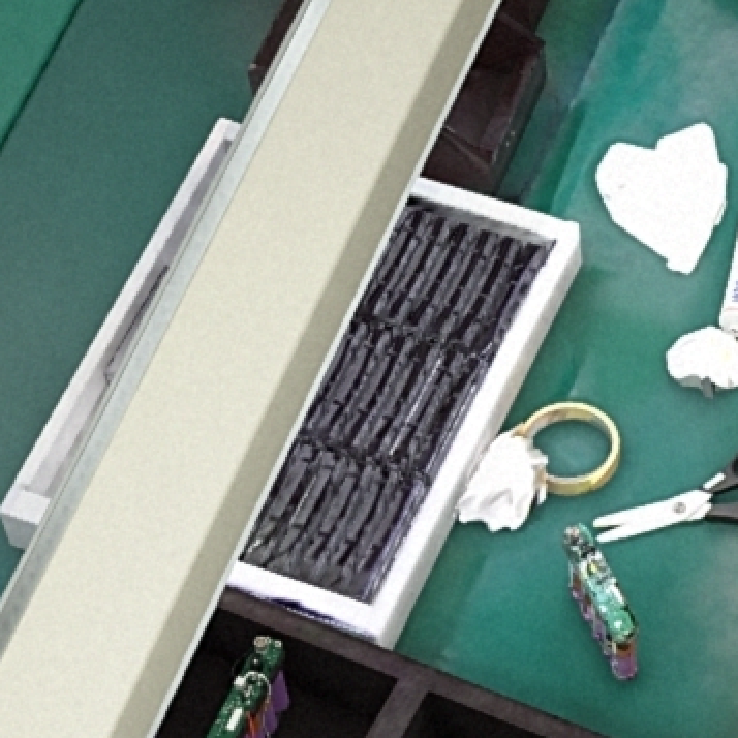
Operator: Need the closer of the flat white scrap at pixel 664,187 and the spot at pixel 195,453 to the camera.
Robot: the spot at pixel 195,453
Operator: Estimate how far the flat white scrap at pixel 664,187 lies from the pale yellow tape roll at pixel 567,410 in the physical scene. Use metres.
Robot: ~0.26 meters
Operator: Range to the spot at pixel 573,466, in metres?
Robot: ~3.22 meters
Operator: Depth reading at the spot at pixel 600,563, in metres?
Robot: ~3.05 meters
